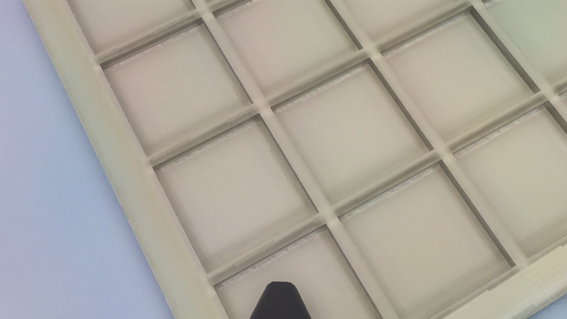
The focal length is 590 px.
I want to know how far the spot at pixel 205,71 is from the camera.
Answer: roughly 13.9cm
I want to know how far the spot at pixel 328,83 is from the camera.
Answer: roughly 13.7cm
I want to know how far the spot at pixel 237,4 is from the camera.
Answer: roughly 14.4cm
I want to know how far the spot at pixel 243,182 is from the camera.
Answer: roughly 12.9cm
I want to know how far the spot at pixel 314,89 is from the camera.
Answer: roughly 13.6cm
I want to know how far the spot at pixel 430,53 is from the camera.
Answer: roughly 14.0cm
